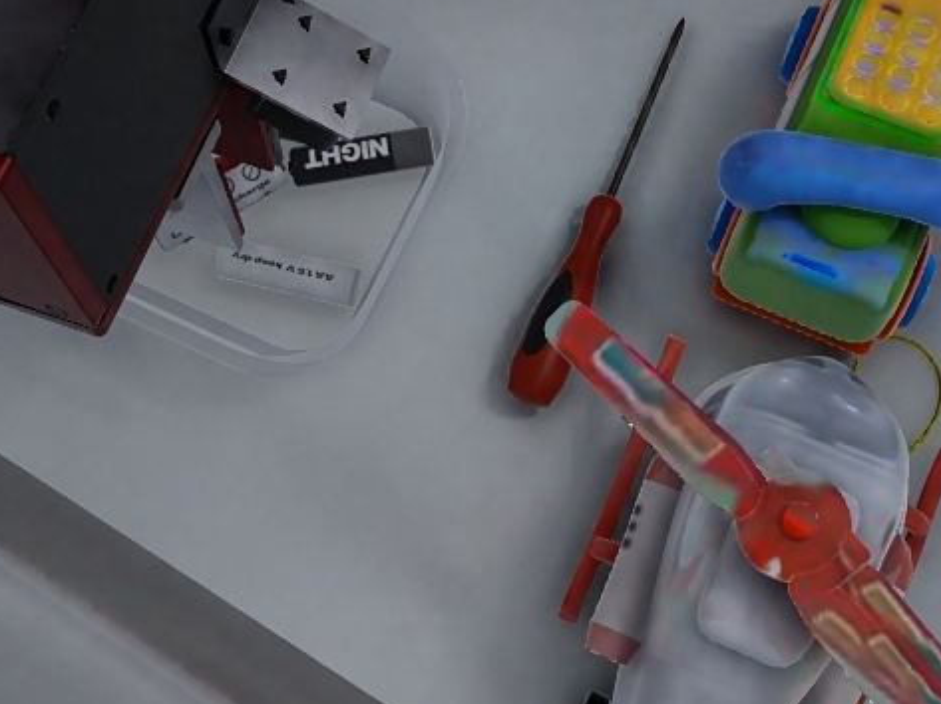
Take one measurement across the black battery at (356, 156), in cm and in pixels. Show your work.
True span ≈ 5.0 cm
Endpoints: (288, 168), (433, 144)
Span in pixels = √((433 - 288)² + (168 - 144)²) = 147 px
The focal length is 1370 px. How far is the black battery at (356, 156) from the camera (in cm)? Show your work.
Distance from the camera = focal length × true span / span in pixels = 1370 × 5.0 / 147 = 46.6 cm
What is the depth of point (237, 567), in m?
0.448
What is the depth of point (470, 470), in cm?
45.1
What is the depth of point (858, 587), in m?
0.332
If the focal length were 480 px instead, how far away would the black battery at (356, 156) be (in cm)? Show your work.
Distance from the camera = focal length × true span / span in pixels = 480 × 5.0 / 147 = 16.3 cm
